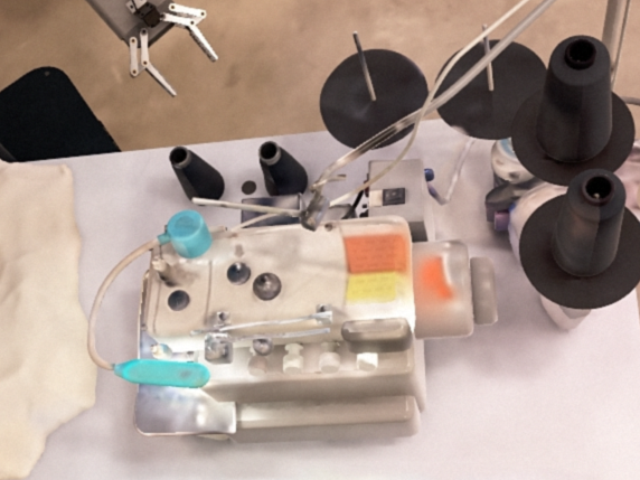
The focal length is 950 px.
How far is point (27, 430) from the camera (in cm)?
124.6
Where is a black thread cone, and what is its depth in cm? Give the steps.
Position in the image: (575, 228)
Edge pixels: (559, 212), (619, 232)
Size in the image = √((619 - 559)² + (232 - 212)²) = 63 px
Real size ≈ 5.6 cm
Depth = focal length · real size / size in the image = 950 · 5.6 / 63 = 84.4 cm
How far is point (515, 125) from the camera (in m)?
1.024
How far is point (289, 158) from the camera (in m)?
1.245
